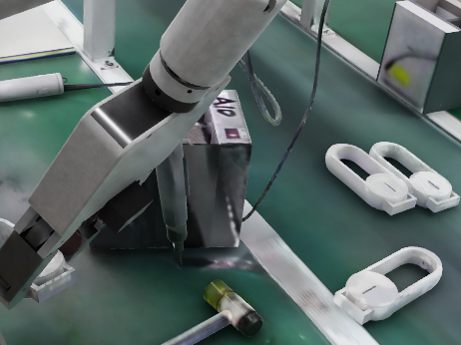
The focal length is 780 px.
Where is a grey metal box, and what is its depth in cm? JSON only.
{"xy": [443, 64], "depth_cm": 126.2}
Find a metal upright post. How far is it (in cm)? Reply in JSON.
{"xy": [94, 29], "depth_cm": 131.1}
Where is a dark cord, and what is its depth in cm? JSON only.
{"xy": [250, 75], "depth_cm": 71.6}
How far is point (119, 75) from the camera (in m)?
1.315
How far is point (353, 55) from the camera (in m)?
1.478
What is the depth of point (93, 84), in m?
1.251
